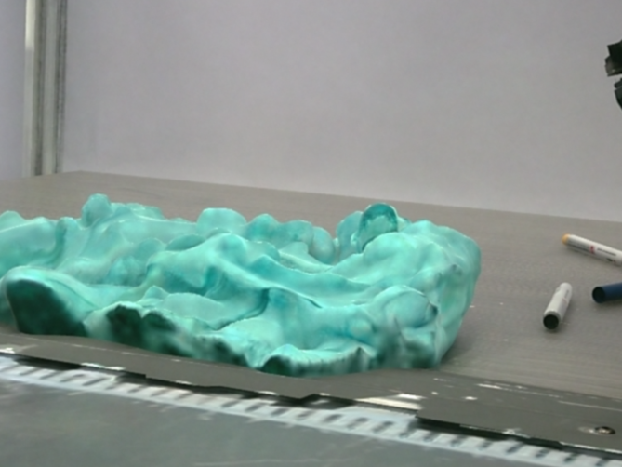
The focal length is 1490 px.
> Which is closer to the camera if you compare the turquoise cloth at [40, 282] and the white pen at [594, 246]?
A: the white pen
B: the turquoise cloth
B
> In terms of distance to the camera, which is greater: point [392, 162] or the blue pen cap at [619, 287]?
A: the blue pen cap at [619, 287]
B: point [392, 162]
B
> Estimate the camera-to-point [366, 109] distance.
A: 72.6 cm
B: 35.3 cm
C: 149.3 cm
C
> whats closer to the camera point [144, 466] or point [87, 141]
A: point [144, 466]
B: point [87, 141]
A
